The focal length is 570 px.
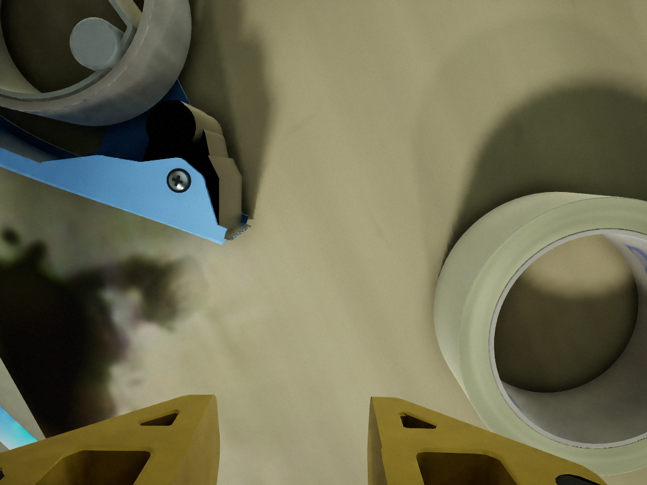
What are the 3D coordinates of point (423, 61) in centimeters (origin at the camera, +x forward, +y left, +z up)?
(23.8, -4.1, 7.5)

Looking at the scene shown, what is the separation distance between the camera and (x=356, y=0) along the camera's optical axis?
0.23m

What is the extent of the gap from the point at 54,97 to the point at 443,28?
5.99 inches

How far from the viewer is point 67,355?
0.838 feet

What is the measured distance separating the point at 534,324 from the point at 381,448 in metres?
0.20

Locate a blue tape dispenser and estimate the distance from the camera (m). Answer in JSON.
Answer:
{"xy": [150, 153], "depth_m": 0.203}

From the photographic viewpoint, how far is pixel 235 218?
228 millimetres

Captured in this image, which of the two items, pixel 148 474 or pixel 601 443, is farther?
pixel 601 443

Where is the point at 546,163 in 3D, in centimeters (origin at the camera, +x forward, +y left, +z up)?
(24.3, -9.5, 3.3)

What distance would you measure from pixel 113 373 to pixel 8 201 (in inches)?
3.45

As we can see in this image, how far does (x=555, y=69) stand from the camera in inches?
9.38

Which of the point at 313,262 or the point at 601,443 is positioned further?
the point at 313,262

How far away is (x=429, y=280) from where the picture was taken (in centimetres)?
25.0

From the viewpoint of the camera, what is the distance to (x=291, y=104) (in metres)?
0.24

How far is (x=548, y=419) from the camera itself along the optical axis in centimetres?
22.4

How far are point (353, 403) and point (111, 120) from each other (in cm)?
15.9

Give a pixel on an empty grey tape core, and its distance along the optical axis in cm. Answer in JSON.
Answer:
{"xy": [130, 86], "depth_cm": 20.4}

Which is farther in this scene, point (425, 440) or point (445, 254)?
point (445, 254)

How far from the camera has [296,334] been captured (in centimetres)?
25.3
